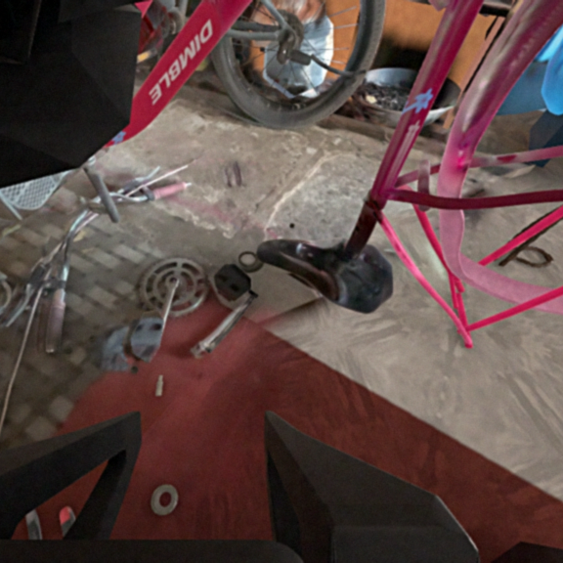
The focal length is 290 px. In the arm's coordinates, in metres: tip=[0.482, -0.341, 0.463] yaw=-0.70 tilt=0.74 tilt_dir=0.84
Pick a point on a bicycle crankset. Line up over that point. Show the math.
Bicycle crankset: pixel (148, 327)
Spot straight below the gripper: (225, 471)
Offset right in the picture ≈ -0.135 m
Offset up in the picture ≈ 0.201 m
Picture right, in the arm's axes = (cos(yaw), sin(yaw)) = (cos(-0.70), sin(-0.70)) = (0.765, -0.644)
Picture up, in the arm's axes = (-sin(yaw), cos(yaw)) = (0.644, 0.765)
Move = offset right × picture right + offset up × picture up = -0.135 × (0.765, -0.644) + 0.201 × (0.644, 0.765) = (0.026, 0.241) m
New position = tip + move = (0.482, -0.341) + (0.026, 0.241) = (0.508, -0.100) m
Length of the move = √(0.026² + 0.241²) = 0.242 m
Lined up before moving (within 0.02 m)? 0.242 ≥ 0.02, so no
